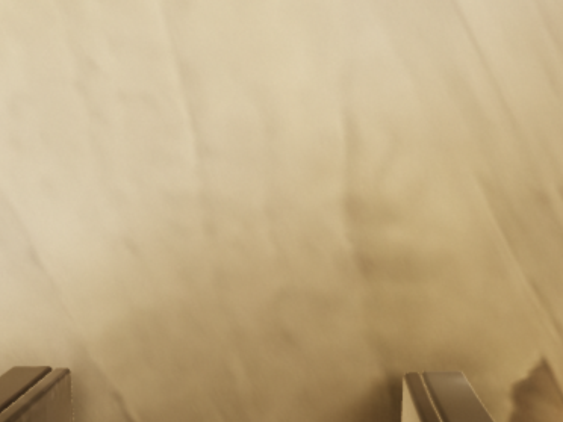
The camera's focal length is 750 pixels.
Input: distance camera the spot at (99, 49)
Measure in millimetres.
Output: Around 91 millimetres
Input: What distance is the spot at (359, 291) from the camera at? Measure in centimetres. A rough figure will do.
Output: Around 9 centimetres
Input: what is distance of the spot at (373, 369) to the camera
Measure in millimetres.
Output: Around 93 millimetres
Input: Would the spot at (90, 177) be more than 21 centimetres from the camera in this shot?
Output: Nope
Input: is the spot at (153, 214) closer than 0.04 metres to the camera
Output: Nope
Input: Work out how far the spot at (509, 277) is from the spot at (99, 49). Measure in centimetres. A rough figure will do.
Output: Around 6 centimetres
